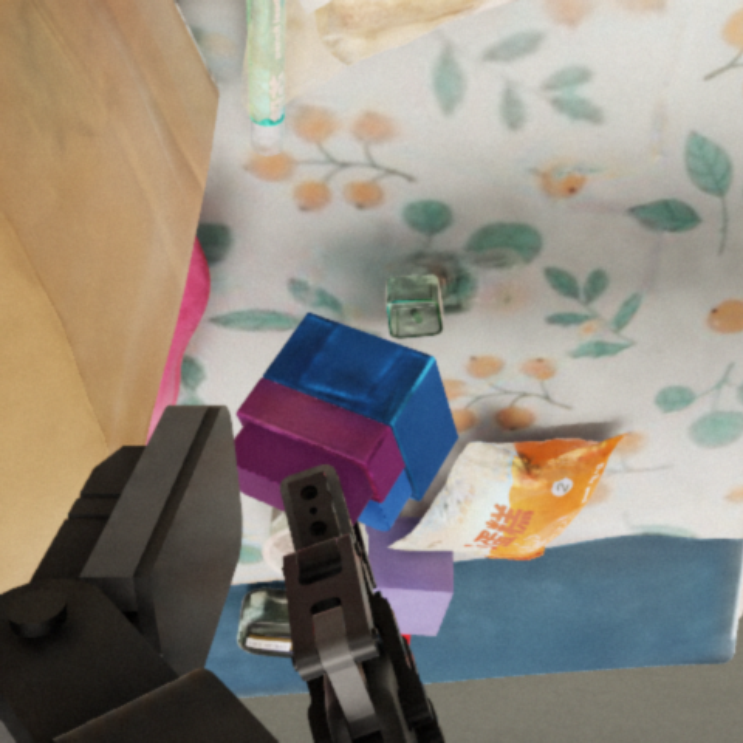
I'm curious how wide the small transparent greenish cube at (406, 316) is. I need it in centimeters. Answer in a sentence.
I'd say 2.6 centimeters.

Give me the range from the camera to the small transparent greenish cube at (406, 316). I need it in centimeters. Tell me briefly.
Approximately 55.1 centimeters.

